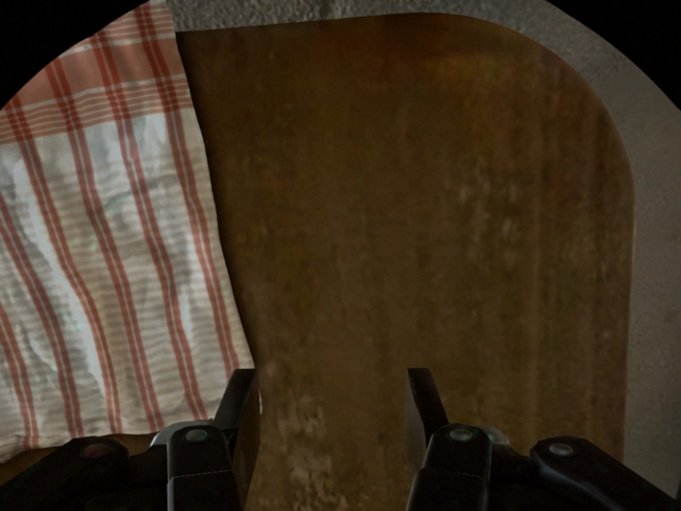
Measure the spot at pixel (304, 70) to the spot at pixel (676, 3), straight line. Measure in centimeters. 40.9 cm
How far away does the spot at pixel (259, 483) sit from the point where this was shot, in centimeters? 49.7 cm
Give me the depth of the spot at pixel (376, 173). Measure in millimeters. 433 mm
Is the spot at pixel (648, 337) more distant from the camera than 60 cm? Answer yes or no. yes
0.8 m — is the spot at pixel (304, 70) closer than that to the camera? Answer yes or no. yes
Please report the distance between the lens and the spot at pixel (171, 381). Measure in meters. 0.462 m
